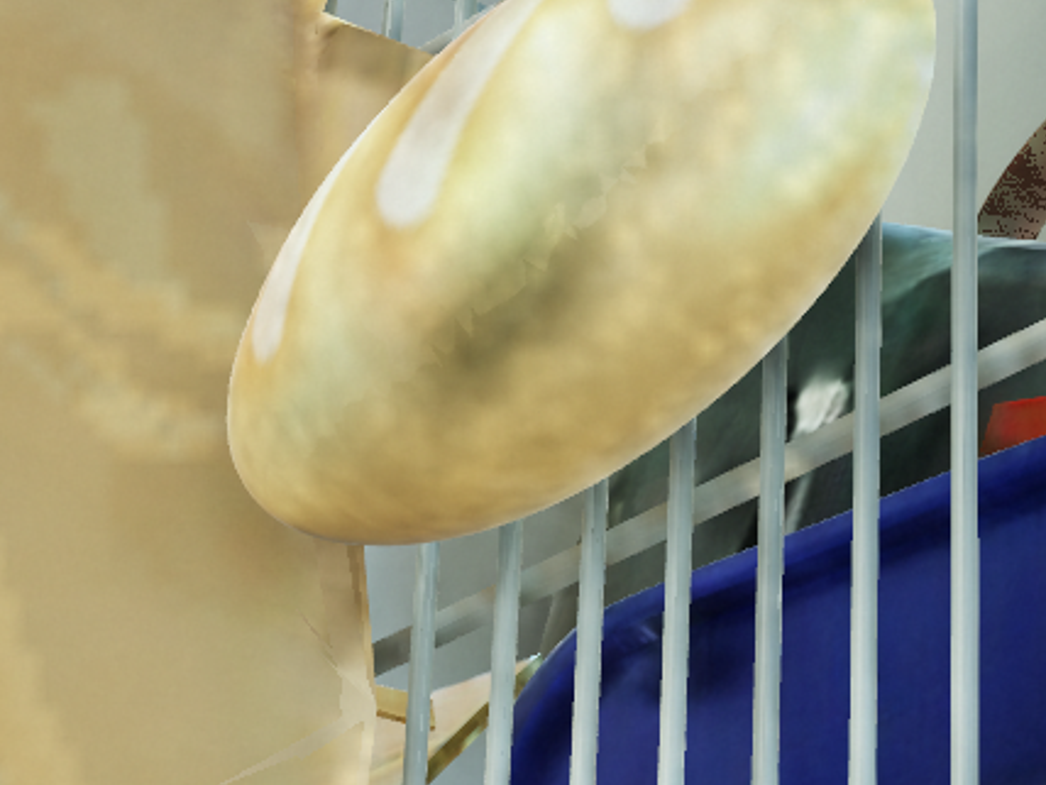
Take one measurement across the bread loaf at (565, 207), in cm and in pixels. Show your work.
Real size ≈ 6.8 cm
Opposite edges: (425, 67), (737, 379)
Apparent size = sqrt((737 - 425)^2 + (379 - 67)^2) = 441 px
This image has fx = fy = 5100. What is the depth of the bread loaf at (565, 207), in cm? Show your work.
Distance from the camera = focal length * real size / apparent size = 5100 * 6.8 / 441 = 78.6 cm
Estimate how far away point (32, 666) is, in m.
0.821
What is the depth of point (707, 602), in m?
1.414
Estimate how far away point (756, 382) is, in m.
1.854
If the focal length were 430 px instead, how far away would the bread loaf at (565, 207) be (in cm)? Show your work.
Distance from the camera = focal length * real size / apparent size = 430 * 6.8 / 441 = 6.6 cm
